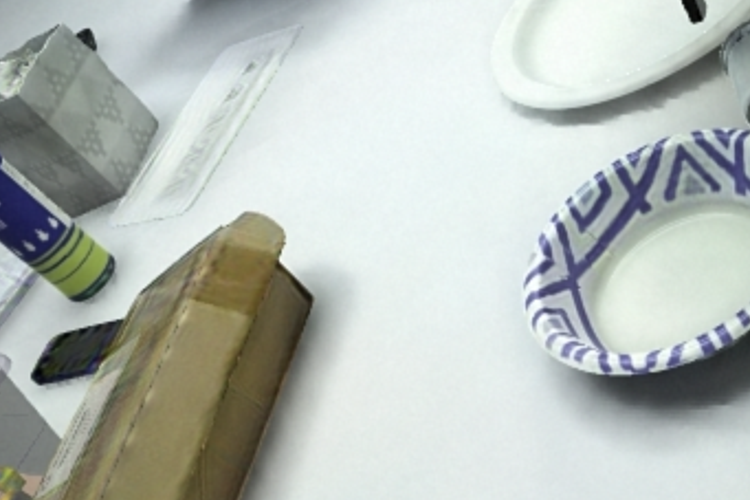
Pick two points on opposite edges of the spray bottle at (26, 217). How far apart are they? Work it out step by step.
Actual size ≈ 4.9 cm
Opposite edges: (3, 244), (45, 196)
Apparent size = √((45 - 3)² + (244 - 196)²) = 64 px
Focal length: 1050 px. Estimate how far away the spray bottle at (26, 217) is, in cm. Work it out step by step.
Distance = focal length · actual size / apparent size = 1050 · 4.9 / 64 = 80.4 cm
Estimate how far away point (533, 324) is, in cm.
51.3
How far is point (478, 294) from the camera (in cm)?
61.2
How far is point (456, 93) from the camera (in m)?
0.776
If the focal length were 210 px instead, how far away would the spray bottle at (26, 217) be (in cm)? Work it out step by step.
Distance = focal length · actual size / apparent size = 210 · 4.9 / 64 = 16.1 cm
